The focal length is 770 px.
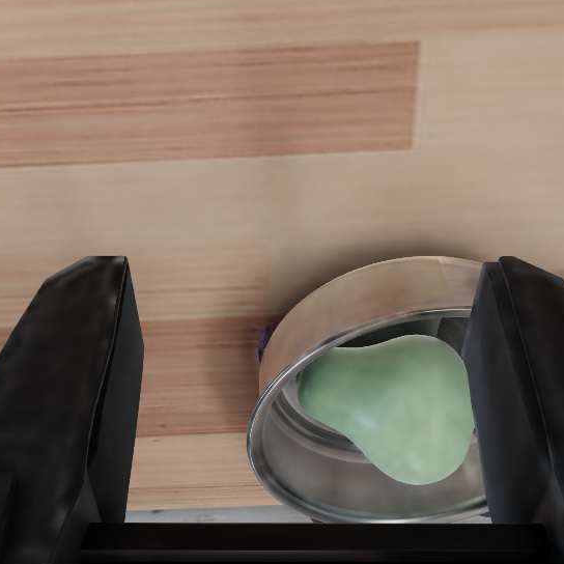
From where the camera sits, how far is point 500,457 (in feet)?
0.343

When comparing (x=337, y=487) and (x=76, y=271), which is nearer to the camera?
(x=76, y=271)

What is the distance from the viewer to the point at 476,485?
0.815ft

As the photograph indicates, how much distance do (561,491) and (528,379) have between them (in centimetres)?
1.6

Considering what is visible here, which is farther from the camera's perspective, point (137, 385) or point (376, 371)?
point (376, 371)

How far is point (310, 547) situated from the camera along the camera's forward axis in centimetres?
8.8

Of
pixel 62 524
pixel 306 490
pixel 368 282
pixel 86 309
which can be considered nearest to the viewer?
pixel 62 524

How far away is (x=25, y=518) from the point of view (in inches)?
3.29

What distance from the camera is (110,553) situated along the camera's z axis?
8.9cm

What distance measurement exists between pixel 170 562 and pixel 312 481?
0.523 feet

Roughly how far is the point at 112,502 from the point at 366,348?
0.127 meters

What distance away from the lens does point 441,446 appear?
200mm

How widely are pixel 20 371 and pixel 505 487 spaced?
0.065 meters

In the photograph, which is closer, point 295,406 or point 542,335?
point 542,335

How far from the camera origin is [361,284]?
202 mm

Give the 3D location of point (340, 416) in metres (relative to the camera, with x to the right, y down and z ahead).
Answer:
(0.016, 0.037, 0.213)

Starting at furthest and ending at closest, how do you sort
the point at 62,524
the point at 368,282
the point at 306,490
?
the point at 306,490, the point at 368,282, the point at 62,524

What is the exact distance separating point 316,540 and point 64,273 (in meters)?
0.051

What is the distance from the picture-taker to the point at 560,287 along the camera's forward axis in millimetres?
108

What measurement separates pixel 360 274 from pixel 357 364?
0.087 feet

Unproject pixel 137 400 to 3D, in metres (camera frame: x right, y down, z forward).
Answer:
(-0.022, 0.018, 0.118)

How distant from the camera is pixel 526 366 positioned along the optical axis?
9.8cm

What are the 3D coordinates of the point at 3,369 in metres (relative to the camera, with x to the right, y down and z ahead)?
(-0.035, 0.011, 0.097)
